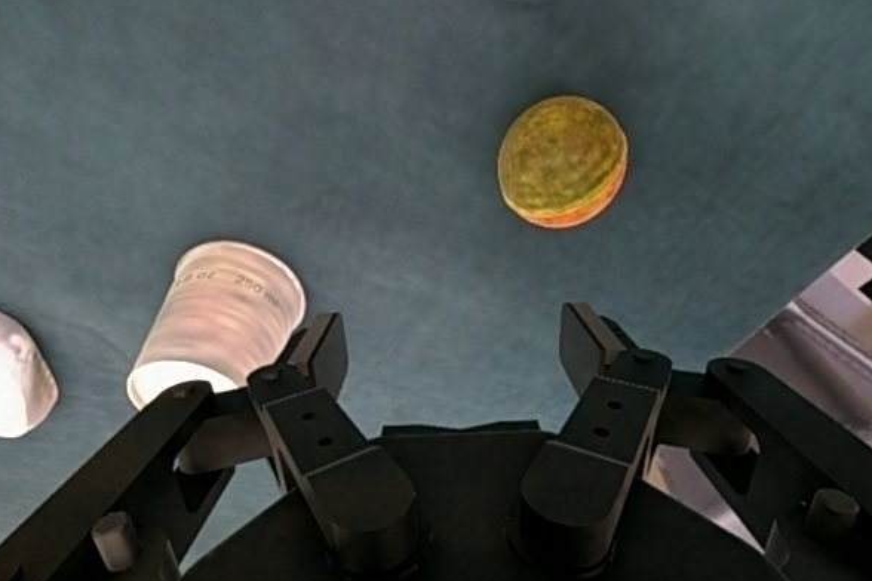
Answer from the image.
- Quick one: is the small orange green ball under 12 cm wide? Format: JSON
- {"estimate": true}
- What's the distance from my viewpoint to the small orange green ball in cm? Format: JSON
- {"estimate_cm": 18}
